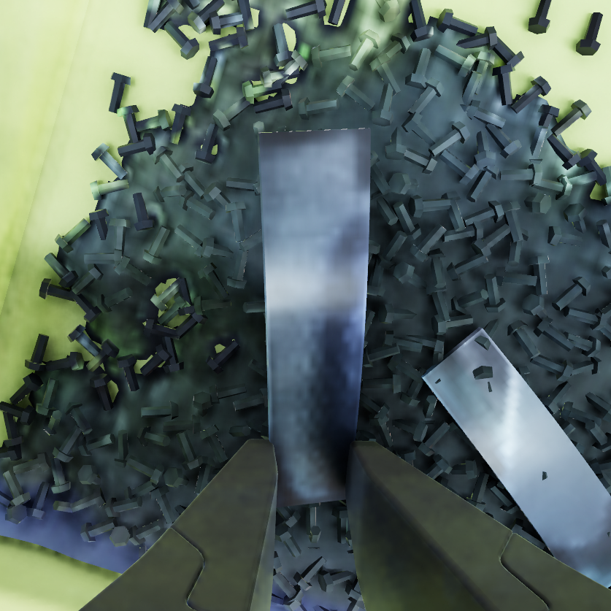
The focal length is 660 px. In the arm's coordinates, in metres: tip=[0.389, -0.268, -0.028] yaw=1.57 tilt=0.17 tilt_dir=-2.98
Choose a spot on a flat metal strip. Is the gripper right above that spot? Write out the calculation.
Flat metal strip: pixel (570, 526)
Going straight down, the gripper lands at: (296, 444)
Gap right in the picture ≈ 0.051 m
Gap up in the picture ≈ -0.014 m
Picture right, in the arm's axes = (cos(yaw), sin(yaw)) = (cos(1.57), sin(1.57)) = (0.001, 1.000)
Picture up, in the arm's axes = (-sin(yaw), cos(yaw)) = (-1.000, 0.001)
Move = gap right × picture right + gap up × picture up = 0.051 × (0.001, 1.000) + (-0.014) × (-1.000, 0.001) = (0.014, 0.051) m
Target = tip + move = (0.389, -0.268) + (0.014, 0.051) = (0.403, -0.217) m
Length of the move = √(0.014² + 0.051²) = 0.053 m
Lined up (within 0.02 m)? 0.053 ≥ 0.02, so no
